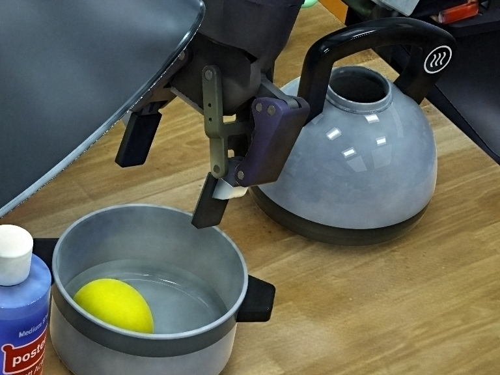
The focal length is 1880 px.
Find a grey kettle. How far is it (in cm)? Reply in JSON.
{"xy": [371, 174], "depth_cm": 129.1}
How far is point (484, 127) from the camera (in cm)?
145.2
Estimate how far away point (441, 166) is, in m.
1.41
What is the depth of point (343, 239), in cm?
131.3
